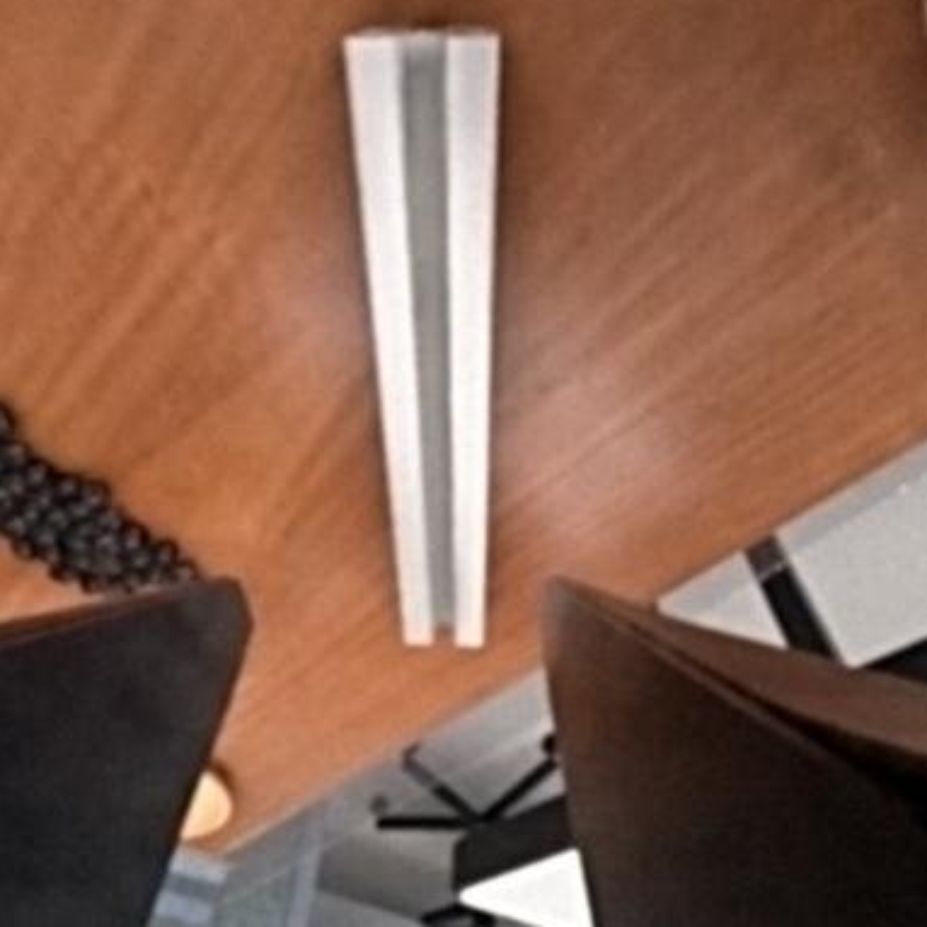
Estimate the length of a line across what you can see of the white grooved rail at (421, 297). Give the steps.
Physical size ≈ 13.0 cm
Edge pixels: (421, 31), (421, 643)
Apparent size = 643 − 31 = 612 px
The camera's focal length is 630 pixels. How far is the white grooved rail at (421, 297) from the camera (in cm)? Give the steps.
Distance = focal length × physical size / apparent size = 630 × 13.0 / 612 = 13.4 cm
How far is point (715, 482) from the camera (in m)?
0.16
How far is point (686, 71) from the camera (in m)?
0.10
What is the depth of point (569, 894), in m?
0.34
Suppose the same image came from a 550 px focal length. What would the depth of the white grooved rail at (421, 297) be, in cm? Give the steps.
Distance = focal length × physical size / apparent size = 550 × 13.0 / 612 = 11.7 cm
